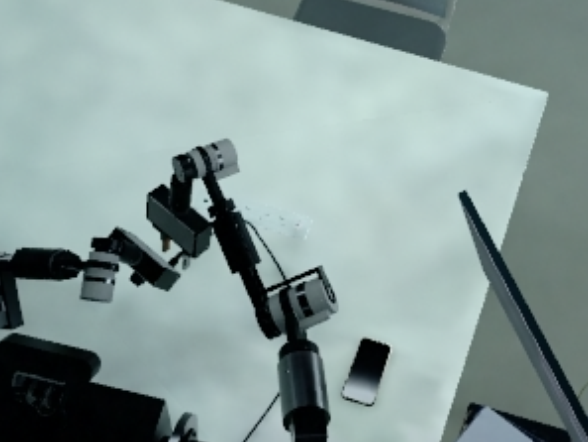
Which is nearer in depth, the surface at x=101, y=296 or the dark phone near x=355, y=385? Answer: surface at x=101, y=296
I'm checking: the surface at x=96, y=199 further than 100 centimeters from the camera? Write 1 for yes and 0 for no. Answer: 1
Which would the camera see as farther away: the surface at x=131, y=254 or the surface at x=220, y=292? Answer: surface at x=220, y=292
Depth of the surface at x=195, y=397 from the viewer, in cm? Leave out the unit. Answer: 246
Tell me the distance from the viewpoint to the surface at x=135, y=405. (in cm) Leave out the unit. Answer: 194
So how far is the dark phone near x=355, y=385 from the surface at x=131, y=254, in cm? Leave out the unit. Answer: 58
